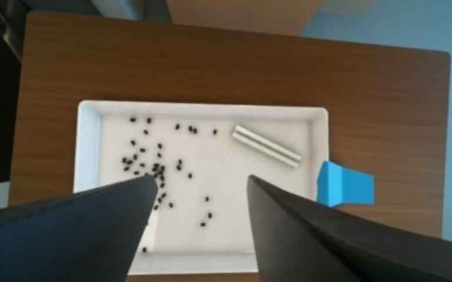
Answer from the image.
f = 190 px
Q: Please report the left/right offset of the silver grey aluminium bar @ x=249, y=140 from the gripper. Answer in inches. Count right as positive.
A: 2.0
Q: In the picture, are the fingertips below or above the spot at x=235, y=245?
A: Above
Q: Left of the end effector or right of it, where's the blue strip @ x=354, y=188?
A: right
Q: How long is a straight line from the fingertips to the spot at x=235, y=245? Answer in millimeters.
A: 286
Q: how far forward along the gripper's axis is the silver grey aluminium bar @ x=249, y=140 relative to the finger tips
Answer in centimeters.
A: 18.6
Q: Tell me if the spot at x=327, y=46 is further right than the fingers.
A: Yes
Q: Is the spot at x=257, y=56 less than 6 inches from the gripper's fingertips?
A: No
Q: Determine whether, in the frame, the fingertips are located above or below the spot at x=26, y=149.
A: Below
